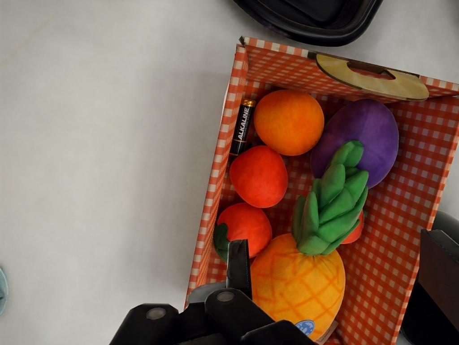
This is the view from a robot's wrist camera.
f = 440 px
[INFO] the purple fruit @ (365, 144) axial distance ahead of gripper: 18.2 cm
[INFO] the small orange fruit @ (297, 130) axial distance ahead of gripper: 19.2 cm
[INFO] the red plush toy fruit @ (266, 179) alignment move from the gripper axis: 1.0 cm left; 2.6 cm down
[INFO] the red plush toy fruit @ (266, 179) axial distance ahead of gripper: 18.5 cm
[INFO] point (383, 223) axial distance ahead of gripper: 20.3 cm
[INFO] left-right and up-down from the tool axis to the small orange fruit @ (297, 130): 1.4 cm right; 1.3 cm up
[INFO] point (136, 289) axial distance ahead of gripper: 22.0 cm
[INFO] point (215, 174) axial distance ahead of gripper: 13.5 cm
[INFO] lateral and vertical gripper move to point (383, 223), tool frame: 9.4 cm right; 7.1 cm down
